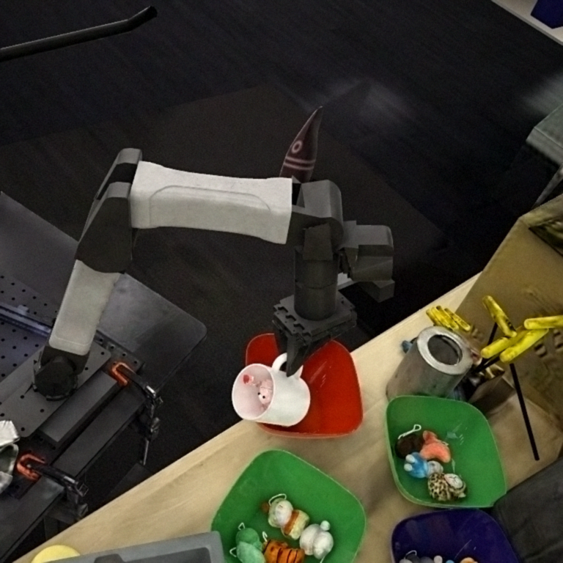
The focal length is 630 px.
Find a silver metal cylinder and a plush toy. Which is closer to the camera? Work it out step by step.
Silver metal cylinder: pixel (438, 370), depth ≈ 106.4 cm
Plush toy: pixel (296, 517), depth ≈ 95.8 cm
Comparison: 95.8 < 106.4
Answer: plush toy
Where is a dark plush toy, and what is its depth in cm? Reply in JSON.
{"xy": [403, 447], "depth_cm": 108.8}
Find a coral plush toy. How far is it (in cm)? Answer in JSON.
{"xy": [430, 443], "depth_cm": 111.1}
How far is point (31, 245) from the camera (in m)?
1.258
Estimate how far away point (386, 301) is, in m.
2.635
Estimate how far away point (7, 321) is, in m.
1.110
